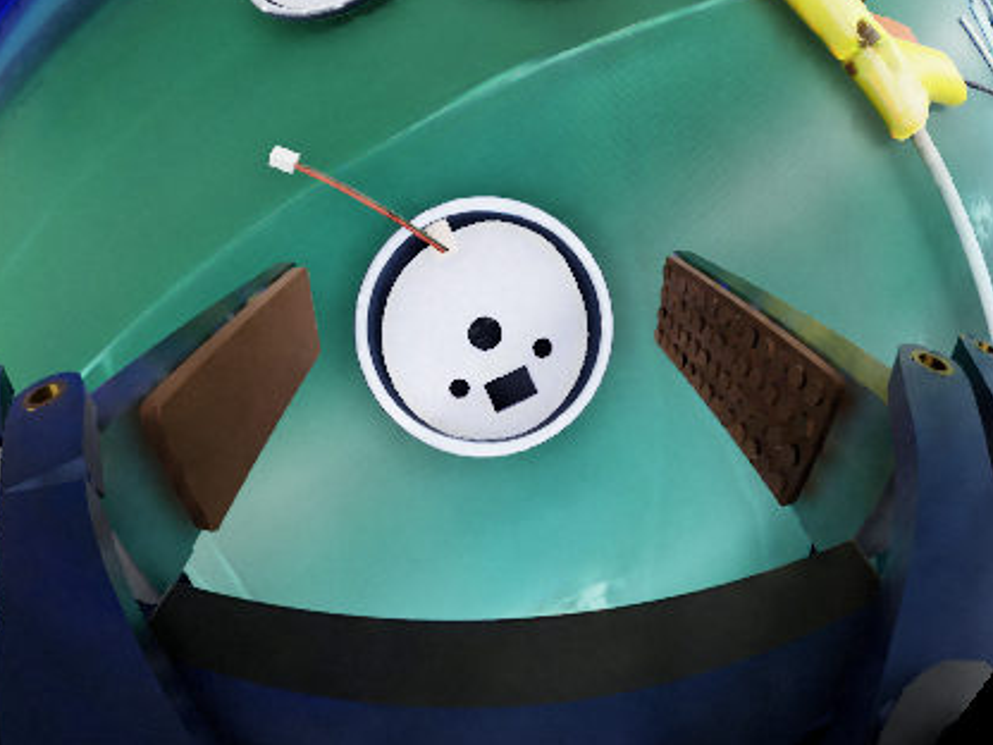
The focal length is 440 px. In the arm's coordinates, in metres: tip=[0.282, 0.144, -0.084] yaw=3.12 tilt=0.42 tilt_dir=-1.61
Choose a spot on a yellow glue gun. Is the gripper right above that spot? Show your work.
Yellow glue gun: pixel (841, 27)
Where the gripper would land: (483, 289)
Error right in the picture ~ 0.151 m
Error up in the picture ~ 0.104 m
Picture right, in the arm's axes = (cos(yaw), sin(yaw)) = (cos(3.12), sin(3.12)) = (-1.000, 0.022)
Picture up, in the arm's axes = (-sin(yaw), cos(yaw)) = (-0.022, -1.000)
Move = error right * picture right + error up * picture up = 0.151 * (-1.000, 0.022) + 0.104 * (-0.022, -1.000) = (-0.153, -0.101) m
Goal = tip + move = (0.282, 0.144) + (-0.153, -0.101) = (0.129, 0.043) m
Length of the move = sqrt((-0.153)**2 + (-0.101)**2) = 0.183 m
Lined up (within 0.02 m)? 0.183 >= 0.02, so no
